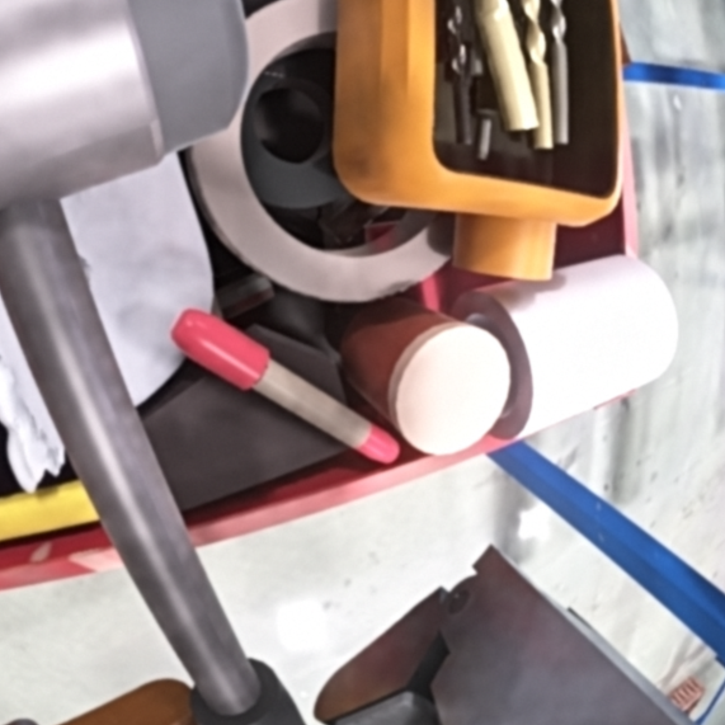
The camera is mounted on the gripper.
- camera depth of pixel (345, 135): 14.6 cm
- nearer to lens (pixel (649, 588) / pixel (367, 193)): Pixel (367, 193)
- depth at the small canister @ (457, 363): 16.4 cm
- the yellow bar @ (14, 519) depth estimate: 16.3 cm
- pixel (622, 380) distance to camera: 19.4 cm
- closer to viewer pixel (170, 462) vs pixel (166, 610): Pixel (166, 610)
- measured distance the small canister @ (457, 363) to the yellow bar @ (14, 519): 17.1 cm
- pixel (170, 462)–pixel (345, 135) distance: 12.4 cm
